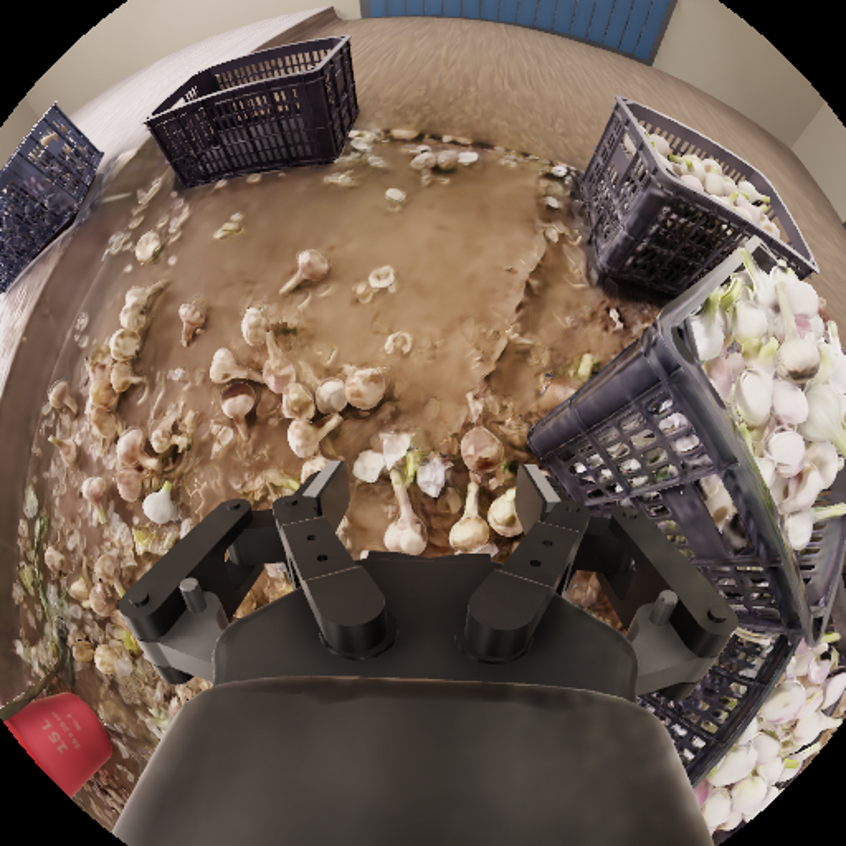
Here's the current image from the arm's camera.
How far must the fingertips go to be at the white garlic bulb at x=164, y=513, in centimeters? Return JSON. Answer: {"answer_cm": 44.0}
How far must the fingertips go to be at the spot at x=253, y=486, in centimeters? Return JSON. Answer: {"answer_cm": 36.5}
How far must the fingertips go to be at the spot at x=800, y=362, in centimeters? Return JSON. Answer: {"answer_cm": 33.6}
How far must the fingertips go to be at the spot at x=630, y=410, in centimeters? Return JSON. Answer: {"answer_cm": 17.5}
